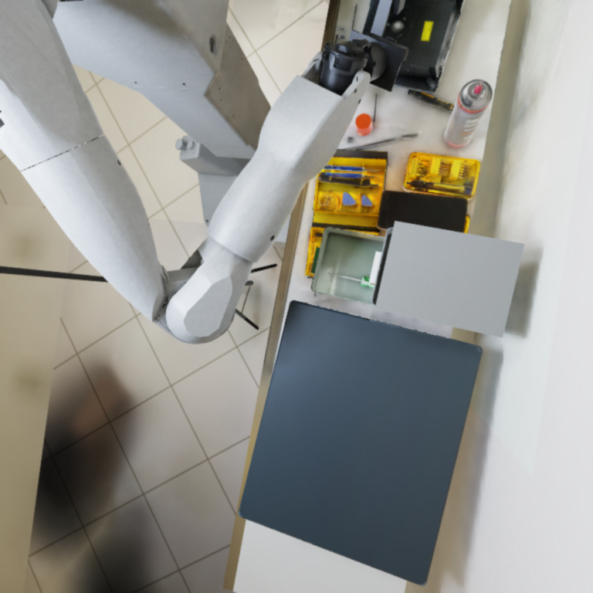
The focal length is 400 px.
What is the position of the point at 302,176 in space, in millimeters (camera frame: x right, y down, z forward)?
(9, -185, 610)

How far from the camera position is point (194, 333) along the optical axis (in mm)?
621

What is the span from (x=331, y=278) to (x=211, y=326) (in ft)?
0.961

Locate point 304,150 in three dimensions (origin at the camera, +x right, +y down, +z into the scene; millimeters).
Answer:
(12, -212, 573)

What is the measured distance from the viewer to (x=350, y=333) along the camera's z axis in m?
0.720

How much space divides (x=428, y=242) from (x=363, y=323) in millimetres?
192

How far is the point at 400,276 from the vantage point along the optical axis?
0.609 metres

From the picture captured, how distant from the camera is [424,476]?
2.233 ft

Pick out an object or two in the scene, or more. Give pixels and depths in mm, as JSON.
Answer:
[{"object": "dark flat rectangular slab", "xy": [380, 420], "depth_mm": 701}, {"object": "screwdriver", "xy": [462, 188], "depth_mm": 803}]

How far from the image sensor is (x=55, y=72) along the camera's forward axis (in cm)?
45.2

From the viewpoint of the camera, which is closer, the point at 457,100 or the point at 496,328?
the point at 496,328

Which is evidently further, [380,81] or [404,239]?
[380,81]

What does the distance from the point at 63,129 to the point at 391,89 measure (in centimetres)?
52.1

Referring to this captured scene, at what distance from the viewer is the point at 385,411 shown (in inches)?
27.55

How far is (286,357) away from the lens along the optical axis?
74.2 centimetres

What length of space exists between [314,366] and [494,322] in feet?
1.019

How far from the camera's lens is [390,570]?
2.241ft
